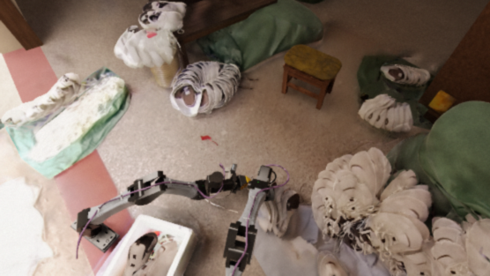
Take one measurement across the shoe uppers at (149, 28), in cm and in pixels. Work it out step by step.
True size ≈ 39.4 cm
Opposite edges: (148, 66), (151, 0)
Apparent size = √((151 - 148)² + (66 - 0)²) = 66 px
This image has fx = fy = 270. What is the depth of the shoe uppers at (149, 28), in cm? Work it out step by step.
Distance = focal length · true size / apparent size = 270 · 39.4 / 66 = 161.2 cm
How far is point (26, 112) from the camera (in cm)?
146.9
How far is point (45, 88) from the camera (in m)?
1.760
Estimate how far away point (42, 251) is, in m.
1.204
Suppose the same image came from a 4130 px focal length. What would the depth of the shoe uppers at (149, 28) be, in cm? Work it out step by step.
Distance = focal length · true size / apparent size = 4130 · 39.4 / 66 = 2465.5 cm
